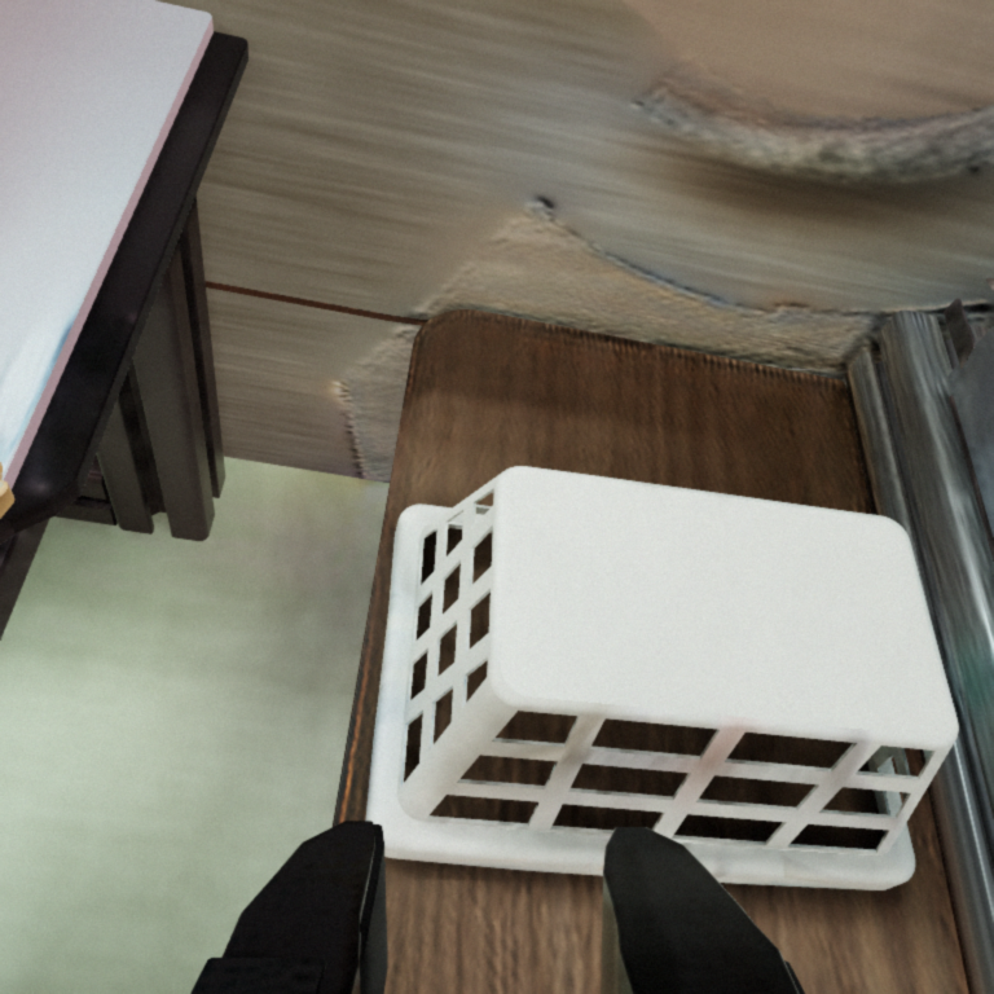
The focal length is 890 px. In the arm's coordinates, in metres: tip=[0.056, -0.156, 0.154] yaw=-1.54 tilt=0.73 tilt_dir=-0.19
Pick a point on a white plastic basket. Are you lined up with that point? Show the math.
White plastic basket: at (813, 625)
Where the gripper would land, going straight down: (421, 951)
Offset right in the picture ≈ 0.081 m
Offset up in the picture ≈ 0.064 m
Picture right, in the arm's axes = (cos(yaw), sin(yaw)) = (cos(-1.54), sin(-1.54)) = (0.031, -1.000)
Picture up, in the arm's axes = (-sin(yaw), cos(yaw)) = (1.000, 0.031)
Move = offset right × picture right + offset up × picture up = 0.081 × (0.031, -1.000) + 0.064 × (1.000, 0.031) = (0.067, -0.079) m
Target = tip + move = (0.056, -0.156) + (0.067, -0.079) = (0.123, -0.235) m
Distance to move = √(0.067² + (-0.079)²) = 0.104 m
Lined up (within 0.02 m)? 0.104 ≥ 0.02, so no
